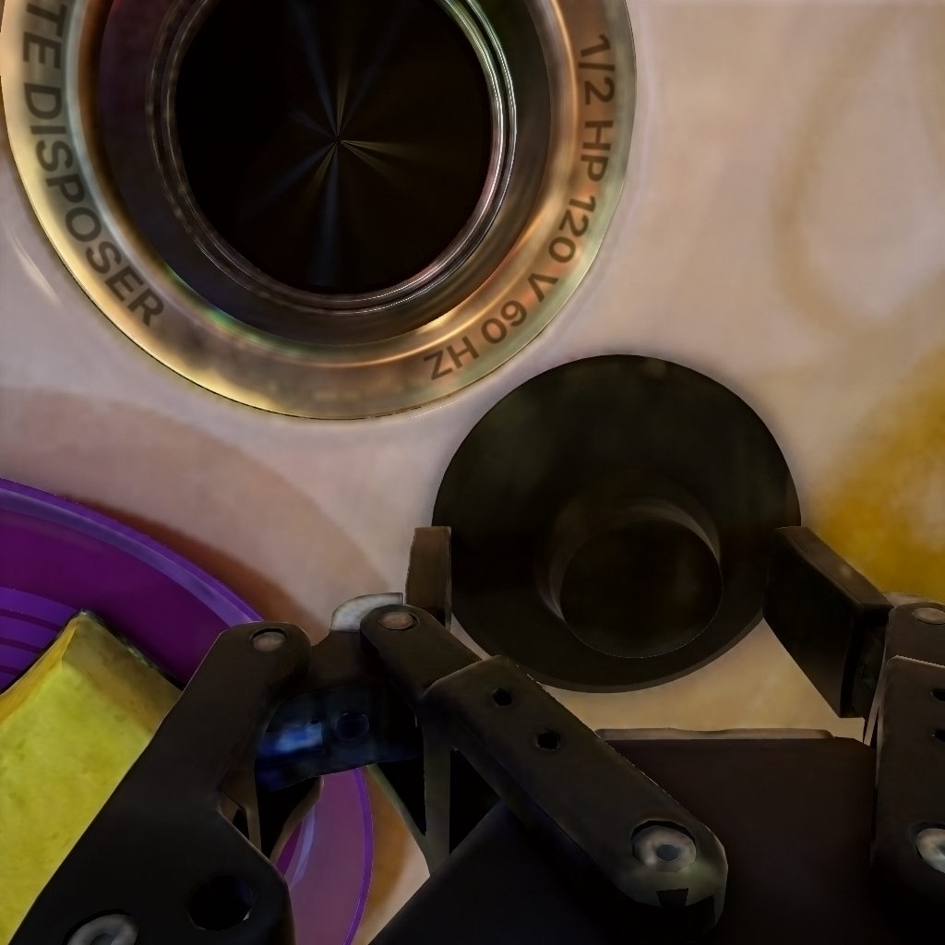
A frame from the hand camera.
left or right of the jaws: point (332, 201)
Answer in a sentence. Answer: To reach point (332, 201), the hand has to go left.
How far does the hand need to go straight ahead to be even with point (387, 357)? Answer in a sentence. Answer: The fingertips would draw level with point (387, 357) after a forward move of 0.007 meters.
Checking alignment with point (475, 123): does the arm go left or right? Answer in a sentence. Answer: With respect to the fingers, point (475, 123) is located on the left.
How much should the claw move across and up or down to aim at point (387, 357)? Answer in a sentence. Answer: Pointing the fingers straight at point (387, 357) calls for a shift of 0.046 meters left and 0.043 meters up.
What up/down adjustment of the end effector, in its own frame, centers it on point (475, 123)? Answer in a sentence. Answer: To line the gripper up with point (475, 123) in its own frame, it must move 0.093 meters up.
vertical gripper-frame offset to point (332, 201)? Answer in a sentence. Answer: The gripper's vertical error to point (332, 201), expressed in its own frame, is 0.075 meters up.
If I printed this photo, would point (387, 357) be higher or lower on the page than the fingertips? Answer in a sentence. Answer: In the photo, point (387, 357) appears higher than the fingertips.
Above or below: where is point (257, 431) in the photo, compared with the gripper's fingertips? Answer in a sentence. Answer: Point (257, 431) appears above the gripper's fingertips in the photo.
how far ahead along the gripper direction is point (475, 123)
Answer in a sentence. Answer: The gripper's remaining advance to be level with point (475, 123) is 0.052 meters.
